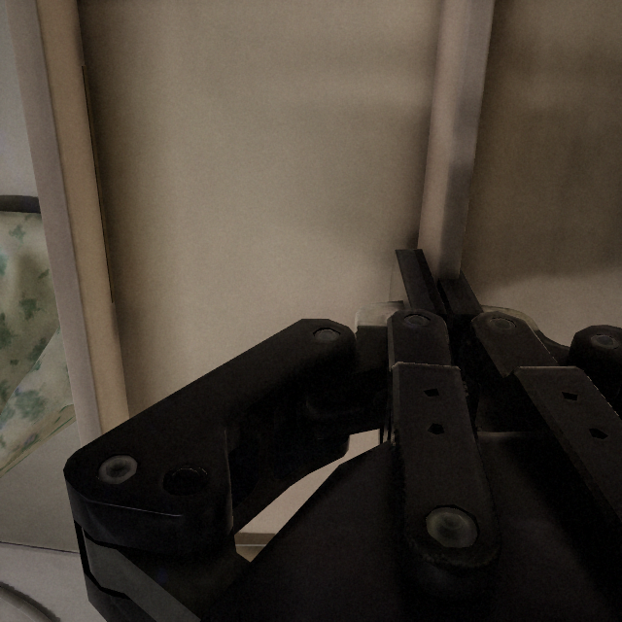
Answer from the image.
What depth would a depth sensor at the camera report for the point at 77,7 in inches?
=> 6 in
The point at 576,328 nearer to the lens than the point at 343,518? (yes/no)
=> no
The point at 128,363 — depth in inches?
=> 7 in
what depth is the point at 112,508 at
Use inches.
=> 3 in
